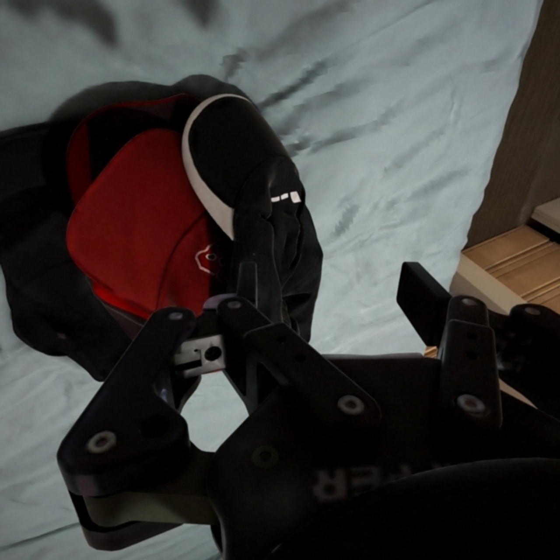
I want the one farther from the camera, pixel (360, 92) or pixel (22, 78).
pixel (360, 92)
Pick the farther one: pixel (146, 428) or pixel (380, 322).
pixel (380, 322)
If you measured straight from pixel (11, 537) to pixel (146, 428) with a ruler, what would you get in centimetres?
84
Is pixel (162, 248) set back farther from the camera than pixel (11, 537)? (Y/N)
N
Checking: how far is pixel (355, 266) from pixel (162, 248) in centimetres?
38
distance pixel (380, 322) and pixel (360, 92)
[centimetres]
46
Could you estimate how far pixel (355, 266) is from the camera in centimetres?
60
